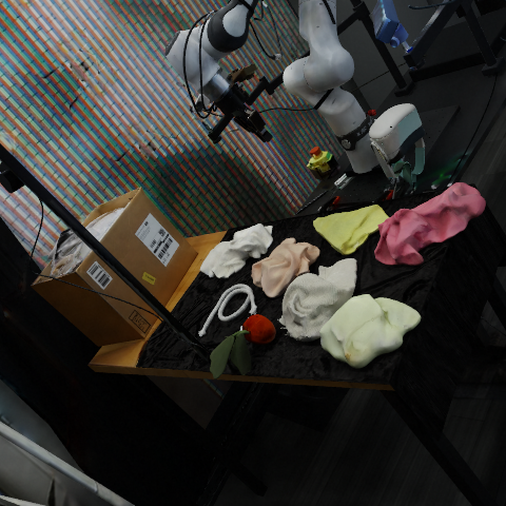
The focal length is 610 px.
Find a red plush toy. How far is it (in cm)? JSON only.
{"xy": [263, 334], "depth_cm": 146.2}
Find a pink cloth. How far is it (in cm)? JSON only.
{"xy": [450, 206], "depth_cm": 138.4}
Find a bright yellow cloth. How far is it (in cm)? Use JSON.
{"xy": [345, 232], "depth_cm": 160.6}
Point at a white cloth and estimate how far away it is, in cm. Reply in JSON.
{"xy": [311, 294], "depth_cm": 142.0}
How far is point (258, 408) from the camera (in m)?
2.412
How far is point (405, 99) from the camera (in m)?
2.317
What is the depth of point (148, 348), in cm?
184.0
